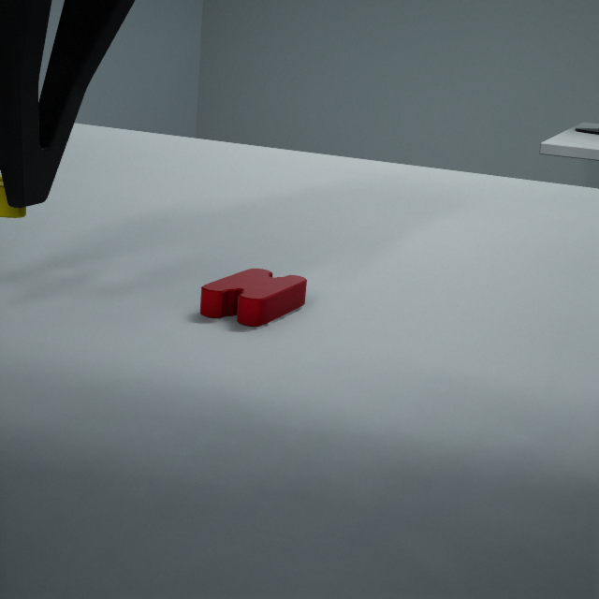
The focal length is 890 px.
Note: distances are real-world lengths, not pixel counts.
measured distance the point at <290, 488> to the point at <126, 591>: 4.0 centimeters
the point at <571, 379> depth estimate: 22.2 centimeters
depth of the point at <126, 591>: 12.0 centimeters
true distance the point at <80, 460> to the point at <30, 51>: 9.7 centimeters
nearer to lens (the point at <30, 51> / the point at <80, 460>): the point at <80, 460>
the point at <94, 153> to the point at <437, 416> dist: 45.7 centimeters
